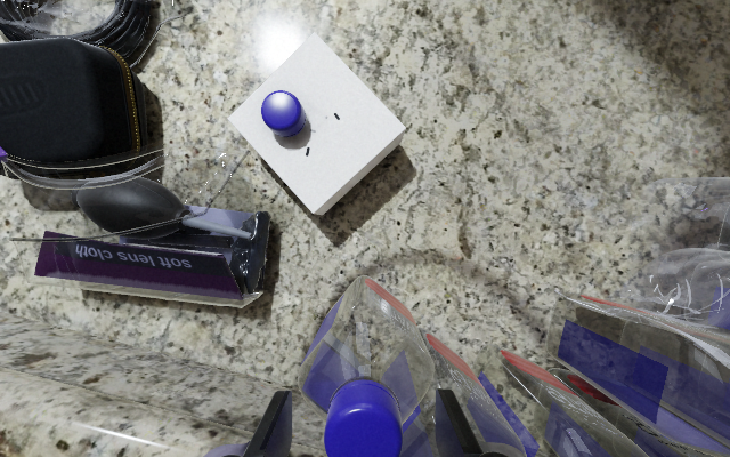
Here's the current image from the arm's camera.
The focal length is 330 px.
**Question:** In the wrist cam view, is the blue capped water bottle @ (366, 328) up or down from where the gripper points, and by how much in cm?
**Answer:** up: 2.0 cm

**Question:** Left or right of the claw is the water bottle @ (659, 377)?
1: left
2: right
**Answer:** 2

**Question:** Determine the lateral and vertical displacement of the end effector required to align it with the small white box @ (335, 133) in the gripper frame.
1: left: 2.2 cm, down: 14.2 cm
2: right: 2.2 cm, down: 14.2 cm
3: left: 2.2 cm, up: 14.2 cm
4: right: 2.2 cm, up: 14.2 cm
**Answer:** 3

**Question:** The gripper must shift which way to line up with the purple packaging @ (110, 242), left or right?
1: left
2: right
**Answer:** 1

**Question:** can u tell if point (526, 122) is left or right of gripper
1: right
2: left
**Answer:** 1

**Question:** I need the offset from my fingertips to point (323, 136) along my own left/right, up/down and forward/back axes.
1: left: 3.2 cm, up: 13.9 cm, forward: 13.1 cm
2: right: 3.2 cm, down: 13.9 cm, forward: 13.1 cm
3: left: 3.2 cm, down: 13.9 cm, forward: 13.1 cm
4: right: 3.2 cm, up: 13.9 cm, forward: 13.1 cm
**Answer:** 1

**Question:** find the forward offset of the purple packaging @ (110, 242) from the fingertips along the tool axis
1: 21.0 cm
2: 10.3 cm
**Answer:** 2

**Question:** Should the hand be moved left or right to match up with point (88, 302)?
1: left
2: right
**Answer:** 1

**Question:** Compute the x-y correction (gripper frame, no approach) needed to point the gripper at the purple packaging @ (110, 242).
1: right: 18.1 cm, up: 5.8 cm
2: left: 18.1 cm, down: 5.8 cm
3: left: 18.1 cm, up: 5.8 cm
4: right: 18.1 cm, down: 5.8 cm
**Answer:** 3

